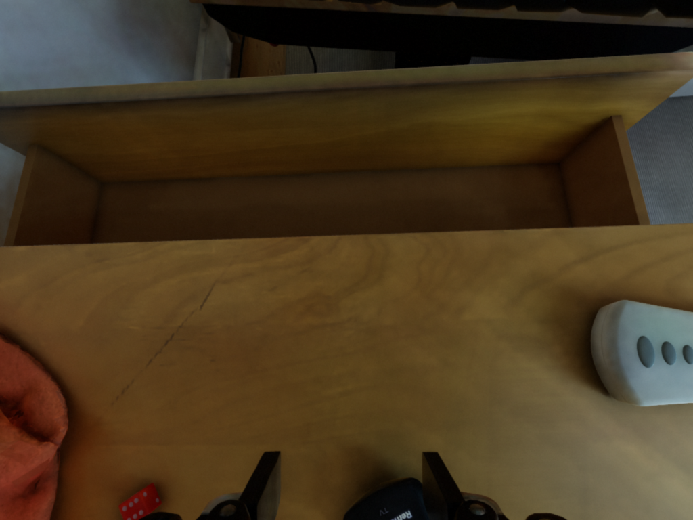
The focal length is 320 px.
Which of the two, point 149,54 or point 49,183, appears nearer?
point 49,183

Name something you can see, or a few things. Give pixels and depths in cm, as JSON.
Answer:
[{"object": "red die", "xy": [134, 509], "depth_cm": 19.6}, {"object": "white controller", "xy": [660, 355], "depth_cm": 18.6}]

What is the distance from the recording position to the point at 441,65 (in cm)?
44.9

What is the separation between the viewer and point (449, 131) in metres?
0.407

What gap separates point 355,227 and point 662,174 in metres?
1.175

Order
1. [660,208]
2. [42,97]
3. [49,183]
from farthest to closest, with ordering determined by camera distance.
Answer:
[660,208] → [49,183] → [42,97]

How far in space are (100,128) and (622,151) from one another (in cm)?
61.6

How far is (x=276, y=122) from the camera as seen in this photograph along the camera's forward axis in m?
0.383

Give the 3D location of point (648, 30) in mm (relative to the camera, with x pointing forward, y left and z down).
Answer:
(358, -334, -254)

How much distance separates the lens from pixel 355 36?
41.1 cm

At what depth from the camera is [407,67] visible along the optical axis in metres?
0.459

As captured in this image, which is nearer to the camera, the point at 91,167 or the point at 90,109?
the point at 90,109

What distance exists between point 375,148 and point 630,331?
0.341 metres

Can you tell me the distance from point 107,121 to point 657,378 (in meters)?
0.545

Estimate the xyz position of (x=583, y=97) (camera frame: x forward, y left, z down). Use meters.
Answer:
(0.354, -0.259, -0.178)

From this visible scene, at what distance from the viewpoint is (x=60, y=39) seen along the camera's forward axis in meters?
0.565

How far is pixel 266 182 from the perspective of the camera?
504 mm

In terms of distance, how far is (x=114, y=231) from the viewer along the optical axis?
1.627 ft
